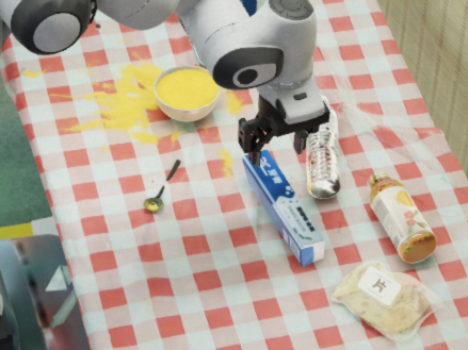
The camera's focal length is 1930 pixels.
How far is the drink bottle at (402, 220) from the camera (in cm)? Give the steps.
Real size: about 15.2 cm
Edges: (379, 181), (425, 258)
Apparent size = sqrt((425 - 379)^2 + (258 - 181)^2) = 90 px
Depth = focal length * real size / apparent size = 1930 * 15.2 / 90 = 326.0 cm
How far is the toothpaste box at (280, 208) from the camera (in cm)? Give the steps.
Real size: about 5.9 cm
Edges: (269, 215), (298, 197)
Apparent size = sqrt((298 - 269)^2 + (215 - 197)^2) = 34 px
Depth = focal length * real size / apparent size = 1930 * 5.9 / 34 = 334.9 cm
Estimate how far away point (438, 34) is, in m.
3.805
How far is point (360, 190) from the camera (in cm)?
328.3
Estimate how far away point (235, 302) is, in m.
3.114
